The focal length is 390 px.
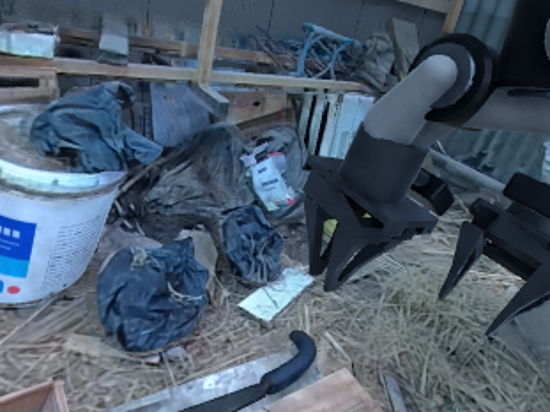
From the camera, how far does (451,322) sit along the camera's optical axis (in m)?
1.001

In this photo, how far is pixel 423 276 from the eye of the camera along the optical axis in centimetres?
112.4

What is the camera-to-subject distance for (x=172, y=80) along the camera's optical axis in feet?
3.504

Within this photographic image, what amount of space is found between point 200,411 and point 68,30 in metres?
1.073

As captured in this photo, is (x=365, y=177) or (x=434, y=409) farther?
(x=434, y=409)

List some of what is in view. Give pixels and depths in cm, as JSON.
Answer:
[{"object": "dark blue bag", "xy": [257, 260], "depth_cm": 104.0}, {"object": "white bucket", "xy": [22, 253], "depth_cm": 77.9}, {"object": "dark crumpled bag", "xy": [91, 137], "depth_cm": 75.9}]

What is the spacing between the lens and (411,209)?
0.307 meters

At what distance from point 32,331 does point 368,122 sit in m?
0.825

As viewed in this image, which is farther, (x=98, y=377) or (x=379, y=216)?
(x=98, y=377)

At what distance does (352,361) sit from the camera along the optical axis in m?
0.904

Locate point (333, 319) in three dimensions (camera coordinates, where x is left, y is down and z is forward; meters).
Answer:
(-0.146, 0.275, 1.021)

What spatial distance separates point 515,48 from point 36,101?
957mm

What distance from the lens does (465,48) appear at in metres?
0.236

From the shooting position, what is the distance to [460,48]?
0.235 m

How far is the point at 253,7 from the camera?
1.608m

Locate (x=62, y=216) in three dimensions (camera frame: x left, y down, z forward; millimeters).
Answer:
(404, 15, 754)

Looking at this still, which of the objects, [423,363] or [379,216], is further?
[423,363]

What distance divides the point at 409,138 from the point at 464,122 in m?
0.038
